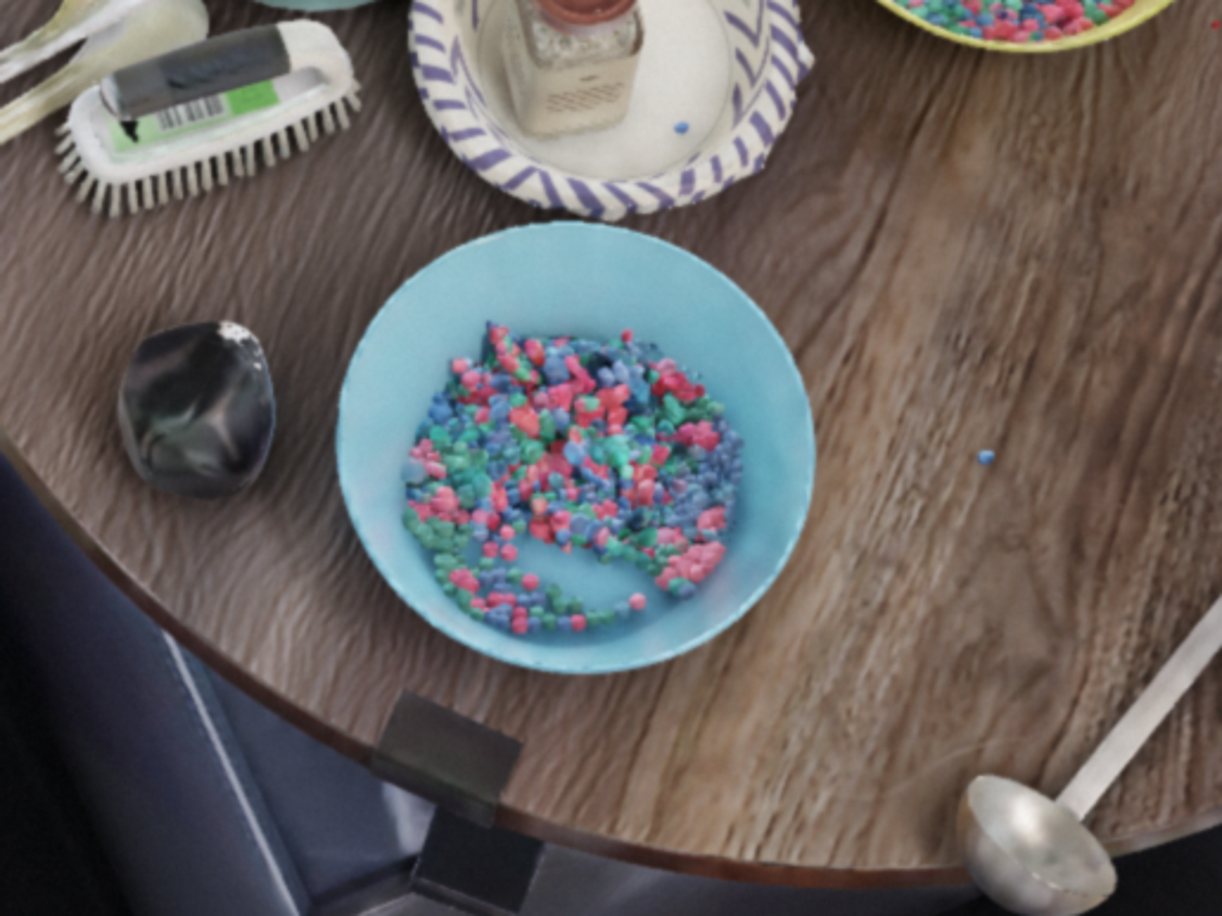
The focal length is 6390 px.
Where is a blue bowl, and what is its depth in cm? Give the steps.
Pixel: (675, 288)
Opposite edges: (336, 448), (815, 448)
Apparent size = 815 - 336 = 479 px
Actual size: about 17.6 cm
Depth = focal length * actual size / apparent size = 6390 * 17.6 / 479 = 234.8 cm
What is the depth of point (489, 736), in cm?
236.1
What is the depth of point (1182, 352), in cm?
245.3
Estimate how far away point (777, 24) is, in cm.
243.2
